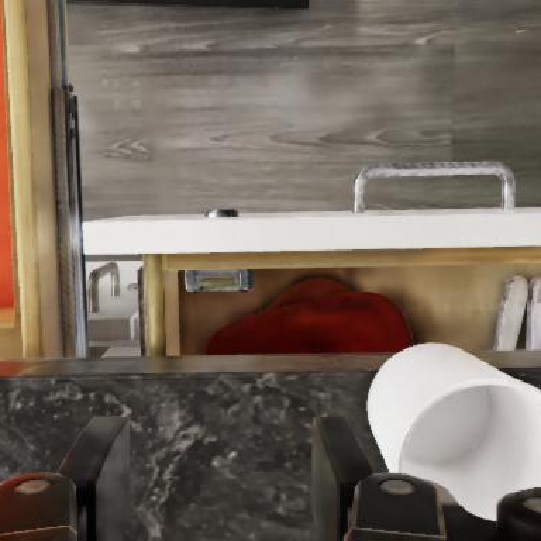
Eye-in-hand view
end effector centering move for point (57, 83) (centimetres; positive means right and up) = -11.4, 13.8
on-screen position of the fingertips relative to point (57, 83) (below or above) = below
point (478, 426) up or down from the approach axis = down
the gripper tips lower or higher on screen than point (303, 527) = higher
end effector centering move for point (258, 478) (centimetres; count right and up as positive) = 1.6, -8.4
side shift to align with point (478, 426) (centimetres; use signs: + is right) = 12.5
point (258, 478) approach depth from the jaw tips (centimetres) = 20.2
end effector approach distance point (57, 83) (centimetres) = 31.9
